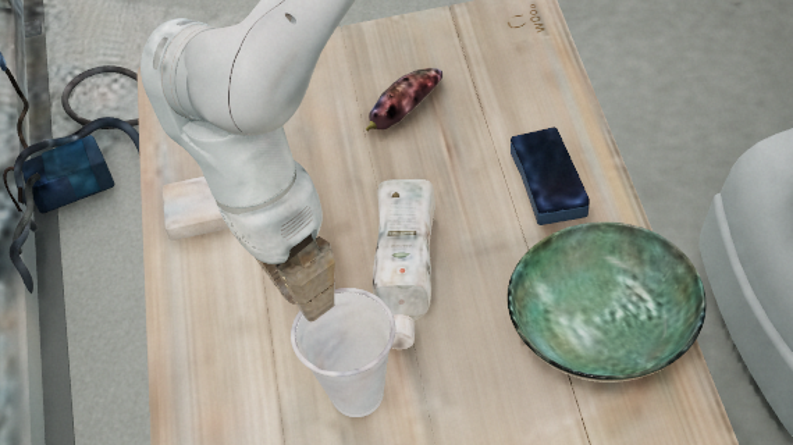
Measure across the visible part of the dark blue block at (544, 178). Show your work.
Real size ≈ 6.3 cm
Edge pixels: (524, 186), (575, 166)
Apparent size = √((575 - 524)² + (186 - 166)²) = 55 px
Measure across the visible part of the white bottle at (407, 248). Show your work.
Real size ≈ 6.0 cm
Edge pixels: (375, 247), (429, 250)
Apparent size = √((429 - 375)² + (250 - 247)²) = 54 px
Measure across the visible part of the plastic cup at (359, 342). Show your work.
Real size ≈ 9.5 cm
Edge pixels: (315, 376), (393, 317)
Apparent size = √((393 - 315)² + (376 - 317)²) = 98 px
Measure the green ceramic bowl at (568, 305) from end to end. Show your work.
Real size ≈ 20.4 cm
Edge pixels: (508, 301), (706, 301)
Apparent size = 706 - 508 = 198 px
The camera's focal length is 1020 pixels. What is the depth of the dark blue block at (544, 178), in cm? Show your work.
Distance = focal length × real size / apparent size = 1020 × 6.3 / 55 = 116.8 cm
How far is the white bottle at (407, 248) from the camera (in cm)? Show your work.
Distance = focal length × real size / apparent size = 1020 × 6.0 / 54 = 113.3 cm
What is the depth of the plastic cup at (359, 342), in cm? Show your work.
Distance = focal length × real size / apparent size = 1020 × 9.5 / 98 = 98.9 cm
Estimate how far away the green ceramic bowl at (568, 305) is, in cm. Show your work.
Distance = focal length × real size / apparent size = 1020 × 20.4 / 198 = 105.1 cm
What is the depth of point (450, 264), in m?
1.191
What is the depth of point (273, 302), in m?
1.193
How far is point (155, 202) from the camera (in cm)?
130.4
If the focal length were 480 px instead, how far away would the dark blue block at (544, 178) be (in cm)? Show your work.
Distance = focal length × real size / apparent size = 480 × 6.3 / 55 = 55.0 cm
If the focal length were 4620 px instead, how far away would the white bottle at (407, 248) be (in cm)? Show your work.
Distance = focal length × real size / apparent size = 4620 × 6.0 / 54 = 513.3 cm
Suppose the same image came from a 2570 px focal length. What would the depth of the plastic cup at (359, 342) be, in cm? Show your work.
Distance = focal length × real size / apparent size = 2570 × 9.5 / 98 = 249.1 cm
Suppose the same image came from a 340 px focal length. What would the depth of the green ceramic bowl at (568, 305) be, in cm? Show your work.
Distance = focal length × real size / apparent size = 340 × 20.4 / 198 = 35.0 cm
